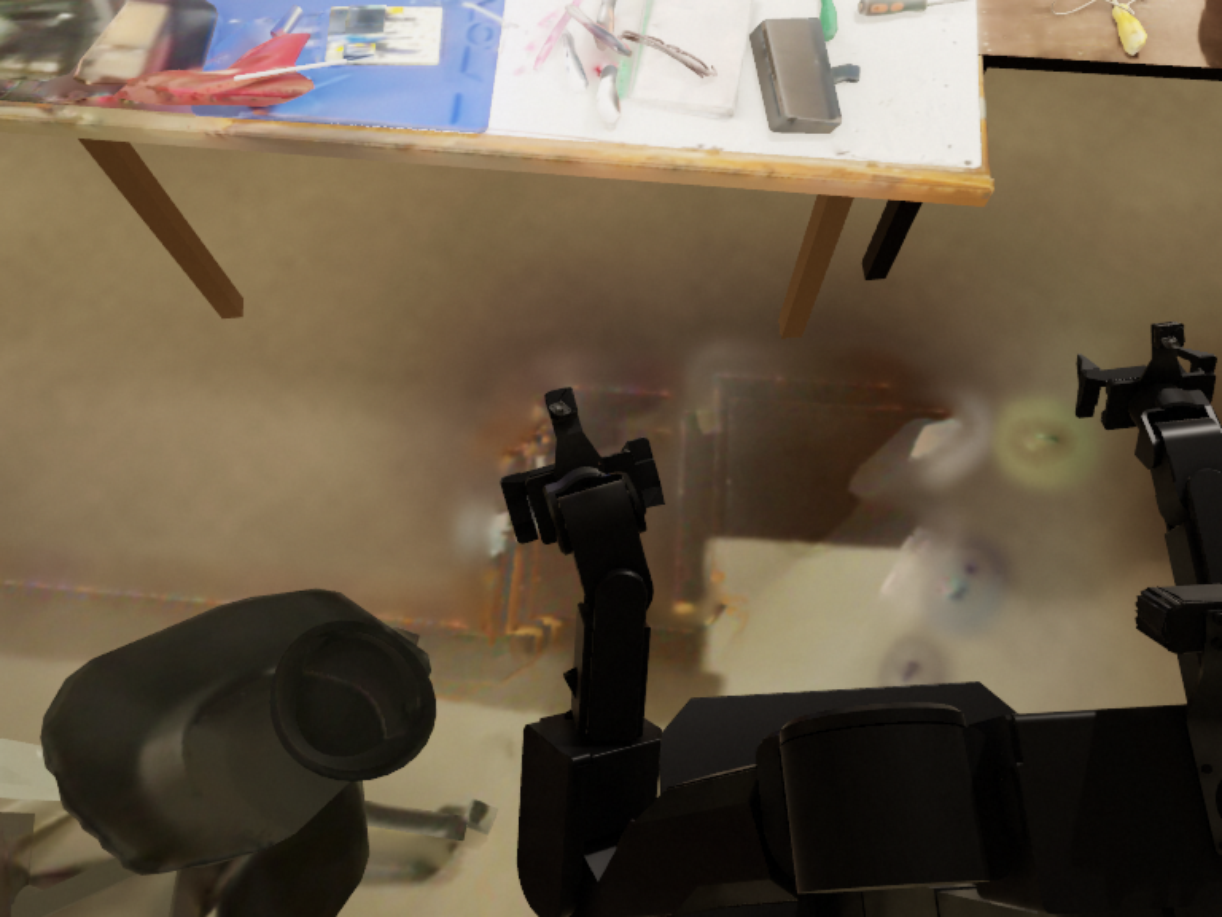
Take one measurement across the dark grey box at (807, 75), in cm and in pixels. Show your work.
Actual size: about 14.0 cm
Edge pixels: (757, 75), (860, 75)
Apparent size = 860 - 757 = 103 px
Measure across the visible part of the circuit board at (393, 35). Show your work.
Actual size: about 15.5 cm
Edge pixels: (327, 35), (440, 35)
Apparent size = 440 - 327 = 113 px
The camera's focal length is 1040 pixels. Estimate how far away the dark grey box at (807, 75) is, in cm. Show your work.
Depth = focal length * actual size / apparent size = 1040 * 14.0 / 103 = 141.4 cm
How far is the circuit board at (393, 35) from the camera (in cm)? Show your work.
Depth = focal length * actual size / apparent size = 1040 * 15.5 / 113 = 142.7 cm
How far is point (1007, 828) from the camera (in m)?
0.63
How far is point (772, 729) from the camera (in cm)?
171.9
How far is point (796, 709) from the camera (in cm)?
173.0
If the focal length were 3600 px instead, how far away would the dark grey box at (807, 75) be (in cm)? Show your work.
Depth = focal length * actual size / apparent size = 3600 * 14.0 / 103 = 489.3 cm
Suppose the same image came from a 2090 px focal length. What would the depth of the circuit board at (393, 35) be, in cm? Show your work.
Depth = focal length * actual size / apparent size = 2090 * 15.5 / 113 = 286.7 cm
